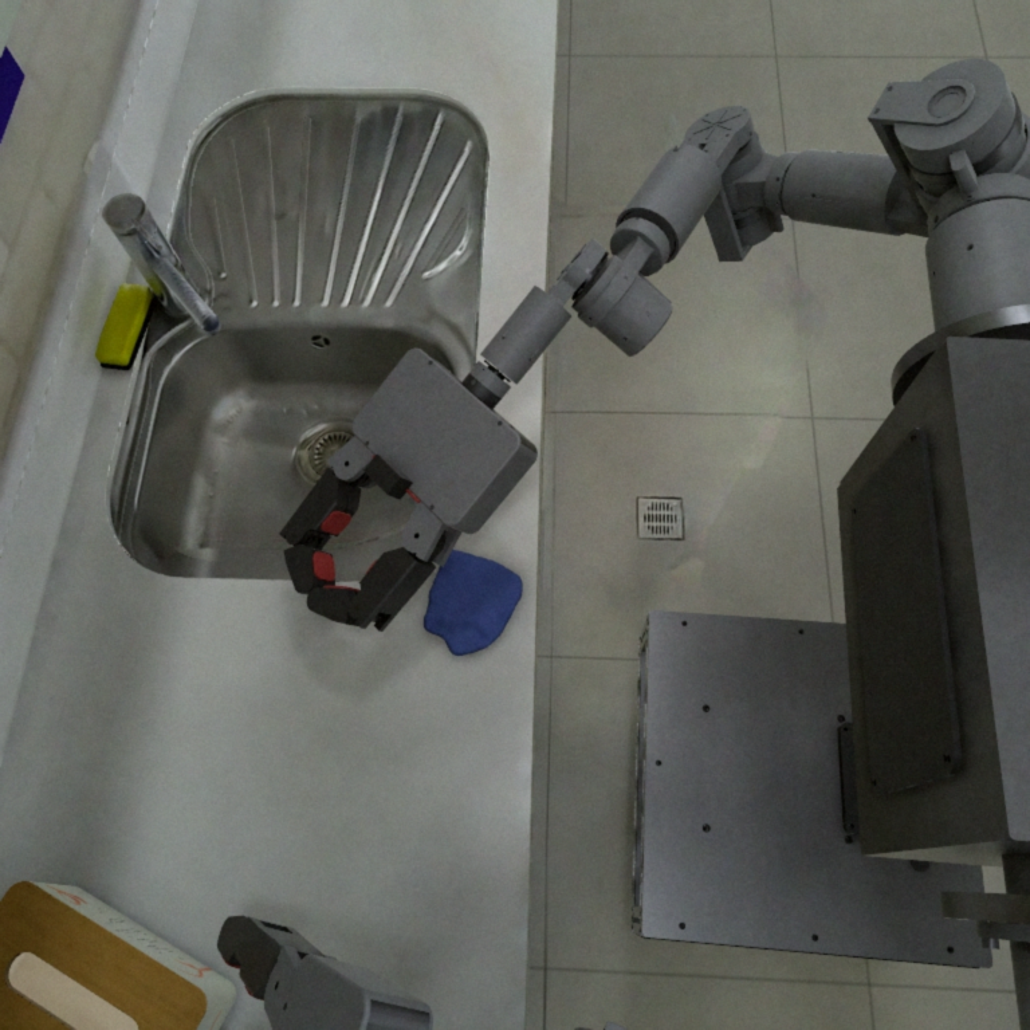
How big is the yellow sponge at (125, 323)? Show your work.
Real size ≈ 12.0 cm
Edge pixels: (109, 368), (140, 285)
Size in the image = √((140 − 109)² + (368 − 285)²) = 89 px
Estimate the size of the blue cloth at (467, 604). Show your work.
Real size ≈ 11.2 cm
Edge pixels: (446, 645), (492, 560)
Size in the image = √((492 − 446)² + (645 − 560)²) = 97 px
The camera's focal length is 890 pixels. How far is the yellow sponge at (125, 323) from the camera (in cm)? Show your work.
Depth = focal length × real size / size in the image = 890 × 12.0 / 89 = 120.0 cm
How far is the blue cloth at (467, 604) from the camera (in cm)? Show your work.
Depth = focal length × real size / size in the image = 890 × 11.2 / 97 = 102.8 cm
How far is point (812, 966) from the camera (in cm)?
167.0
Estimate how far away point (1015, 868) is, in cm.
54.5
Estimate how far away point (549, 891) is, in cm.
173.5
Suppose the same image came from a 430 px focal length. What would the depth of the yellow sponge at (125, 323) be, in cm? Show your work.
Depth = focal length × real size / size in the image = 430 × 12.0 / 89 = 58.0 cm
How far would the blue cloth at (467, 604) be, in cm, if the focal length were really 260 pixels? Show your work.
Depth = focal length × real size / size in the image = 260 × 11.2 / 97 = 30.0 cm
